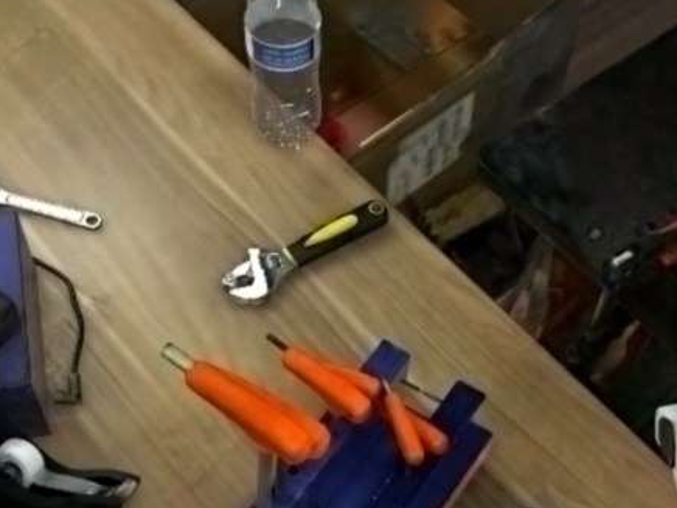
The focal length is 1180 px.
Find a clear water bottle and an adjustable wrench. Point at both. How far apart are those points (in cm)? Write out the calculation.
Clear water bottle: at (278, 81), depth ≈ 105.9 cm
Adjustable wrench: at (302, 250), depth ≈ 105.8 cm
Gap across the image ≈ 15.3 cm
Depth gap = 105.9 - 105.8 = 0.1 cm
Total distance = √(gap across the image² + depth gap²) = √(15.3² + 0.1²) = 15.3 cm
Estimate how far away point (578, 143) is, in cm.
103.4
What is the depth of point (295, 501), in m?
0.85
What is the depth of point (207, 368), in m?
0.72
